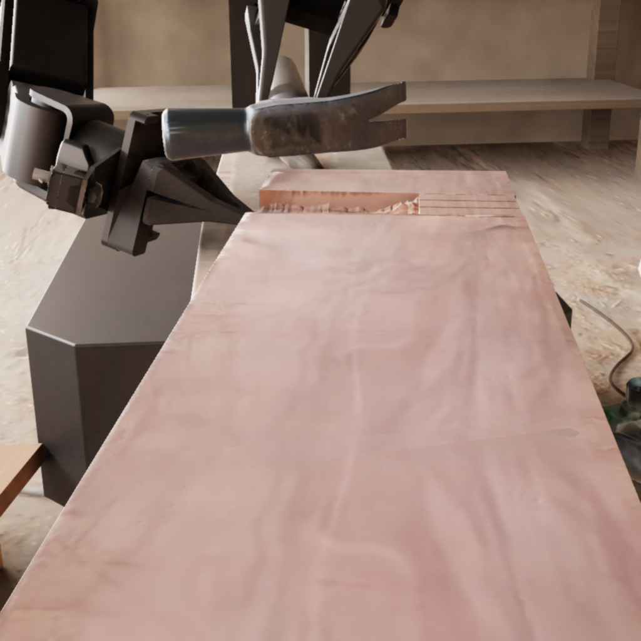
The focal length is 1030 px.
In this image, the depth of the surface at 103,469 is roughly 0.34 meters.
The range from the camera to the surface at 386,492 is 0.32 meters.
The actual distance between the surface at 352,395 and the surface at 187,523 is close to 0.10 meters.
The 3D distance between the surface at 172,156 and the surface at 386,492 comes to 0.24 meters.
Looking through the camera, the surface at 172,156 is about 0.50 meters away.
